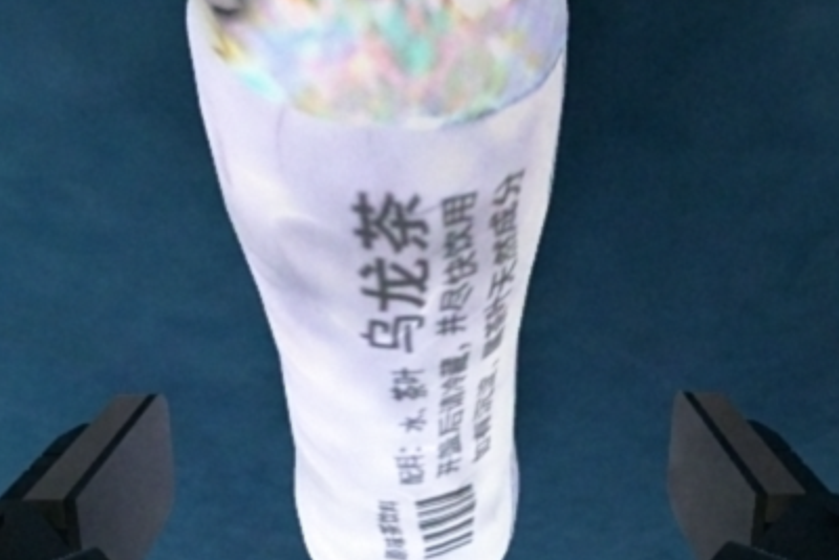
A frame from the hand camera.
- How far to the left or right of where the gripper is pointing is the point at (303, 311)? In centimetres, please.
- 2.2 centimetres to the left
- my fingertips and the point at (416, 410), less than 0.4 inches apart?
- No
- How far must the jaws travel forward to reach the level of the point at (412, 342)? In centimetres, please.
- 0.9 centimetres
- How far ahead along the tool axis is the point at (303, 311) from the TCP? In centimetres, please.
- 1.0 centimetres
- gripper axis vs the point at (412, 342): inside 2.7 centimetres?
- Yes
